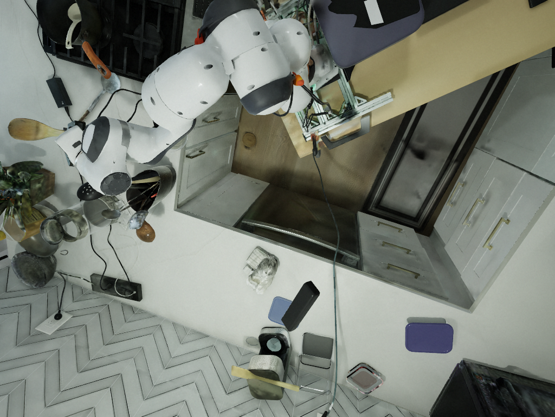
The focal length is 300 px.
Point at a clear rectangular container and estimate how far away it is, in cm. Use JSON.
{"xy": [315, 358], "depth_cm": 149.9}
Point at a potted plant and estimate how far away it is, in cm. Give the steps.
Location: (30, 175)
Edge pixels: (27, 160), (27, 217)
Apparent size = 217 - 160 = 57 px
True size ≈ 25.1 cm
Depth = focal length * true size / apparent size = 300 * 25.1 / 57 = 132.1 cm
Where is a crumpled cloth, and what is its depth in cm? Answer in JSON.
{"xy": [264, 274], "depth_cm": 125.9}
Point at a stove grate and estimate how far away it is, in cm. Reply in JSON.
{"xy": [160, 8], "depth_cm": 104.1}
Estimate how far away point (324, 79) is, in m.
1.168
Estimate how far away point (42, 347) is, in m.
1.311
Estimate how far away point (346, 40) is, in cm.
95.8
